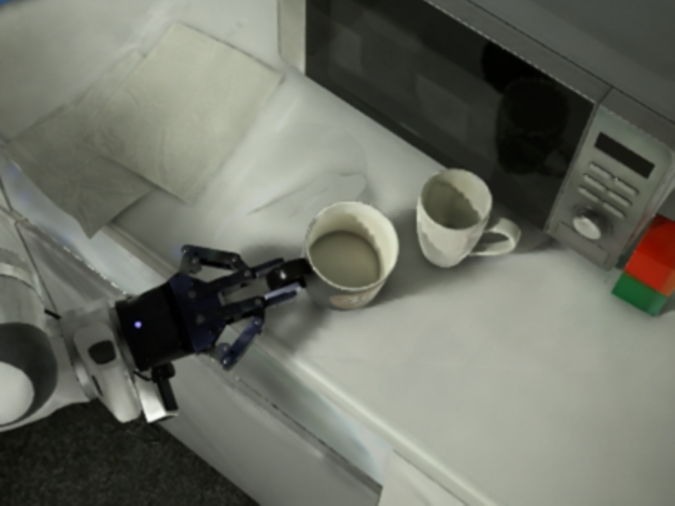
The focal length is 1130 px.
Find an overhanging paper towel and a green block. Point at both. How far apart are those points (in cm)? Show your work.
Overhanging paper towel: at (67, 177), depth ~ 122.8 cm
Green block: at (654, 299), depth ~ 112.1 cm
Difference in the image plane ~ 61.7 cm
Depth difference = 122.8 - 112.1 = 10.7 cm
Total distance = sqrt(difference in the image plane**2 + depth difference**2) = sqrt(61.7**2 + 10.7**2) = 62.6 cm
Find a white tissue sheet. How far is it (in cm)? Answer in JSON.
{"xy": [221, 92], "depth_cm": 127.7}
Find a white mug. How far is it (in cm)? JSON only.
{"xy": [465, 193], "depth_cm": 114.3}
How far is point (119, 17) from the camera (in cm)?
133.5
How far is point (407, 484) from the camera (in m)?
1.203
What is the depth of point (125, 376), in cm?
100.7
